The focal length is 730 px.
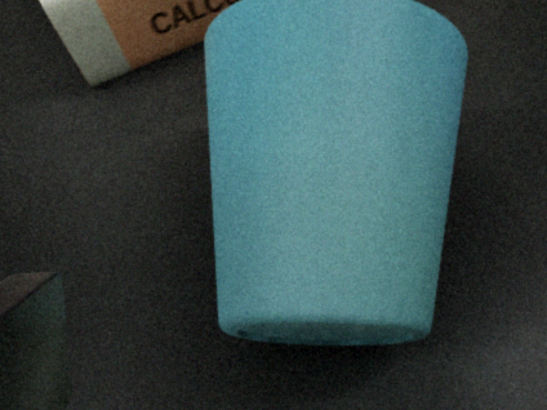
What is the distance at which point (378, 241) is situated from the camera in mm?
171

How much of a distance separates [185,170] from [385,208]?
0.320 ft

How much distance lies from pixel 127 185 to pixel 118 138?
0.062 ft

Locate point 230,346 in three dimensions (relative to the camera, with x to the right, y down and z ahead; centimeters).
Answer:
(-1.2, 4.2, 22.4)

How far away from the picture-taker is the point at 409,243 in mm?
175

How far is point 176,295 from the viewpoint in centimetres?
23.3

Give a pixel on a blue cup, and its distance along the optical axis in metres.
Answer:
(311,232), 0.171 metres

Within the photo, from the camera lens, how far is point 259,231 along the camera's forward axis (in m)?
0.176

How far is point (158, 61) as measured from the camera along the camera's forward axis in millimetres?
273

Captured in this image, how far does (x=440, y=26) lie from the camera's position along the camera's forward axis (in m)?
0.187

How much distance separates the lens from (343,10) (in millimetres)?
178

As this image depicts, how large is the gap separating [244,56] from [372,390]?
102mm

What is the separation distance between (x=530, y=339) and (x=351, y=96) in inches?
3.80

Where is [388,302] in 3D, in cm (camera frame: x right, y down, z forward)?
(2.7, 2.3, 17.1)

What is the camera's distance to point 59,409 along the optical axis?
11.5cm
